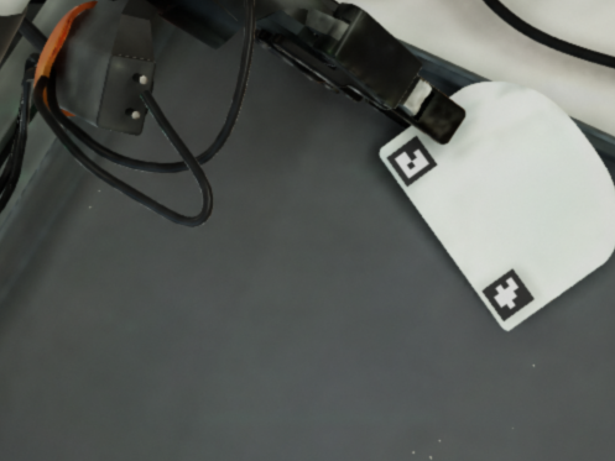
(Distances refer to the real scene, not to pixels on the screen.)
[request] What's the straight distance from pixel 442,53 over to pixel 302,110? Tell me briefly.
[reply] About 3.3 in.
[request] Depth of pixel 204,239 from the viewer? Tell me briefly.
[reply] Estimated at 40.3 in.
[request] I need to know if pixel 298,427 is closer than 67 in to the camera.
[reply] yep
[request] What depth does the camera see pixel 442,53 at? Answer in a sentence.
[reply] Its depth is about 41.5 in.
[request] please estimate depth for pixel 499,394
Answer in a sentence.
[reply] That's 38.5 in.
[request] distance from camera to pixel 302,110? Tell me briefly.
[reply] Depth: 41.2 in.
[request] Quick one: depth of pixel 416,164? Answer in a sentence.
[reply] It's 39.9 in away.
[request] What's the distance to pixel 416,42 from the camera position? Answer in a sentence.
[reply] I'd say 41.6 in.
